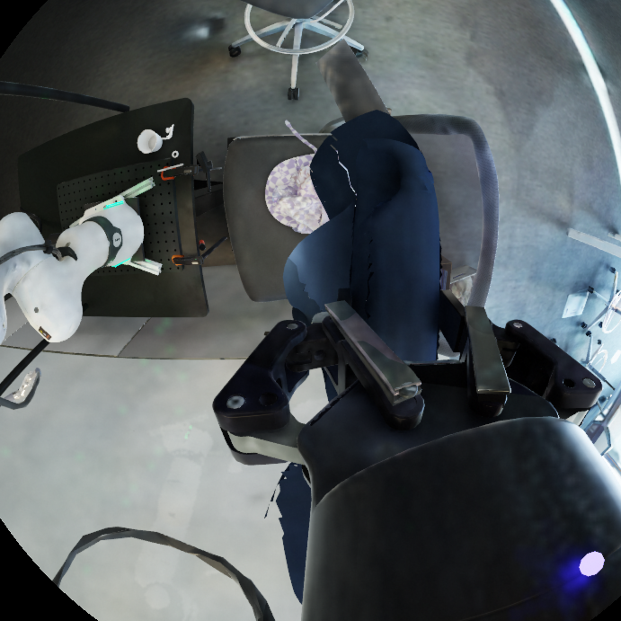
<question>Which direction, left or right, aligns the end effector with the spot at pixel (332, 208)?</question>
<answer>Left</answer>
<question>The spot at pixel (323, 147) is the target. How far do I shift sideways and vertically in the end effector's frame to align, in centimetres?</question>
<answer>5.2 centimetres to the left; 10.4 centimetres up</answer>
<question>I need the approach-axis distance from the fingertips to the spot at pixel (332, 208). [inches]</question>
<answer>5.8 inches</answer>
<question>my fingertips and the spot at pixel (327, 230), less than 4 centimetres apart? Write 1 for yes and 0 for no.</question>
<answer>0</answer>
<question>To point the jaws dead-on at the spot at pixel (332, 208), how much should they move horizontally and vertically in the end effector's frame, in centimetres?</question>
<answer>4.5 centimetres to the left; 4.1 centimetres up</answer>
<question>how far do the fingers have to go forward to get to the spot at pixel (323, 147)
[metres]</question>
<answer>0.130 metres</answer>
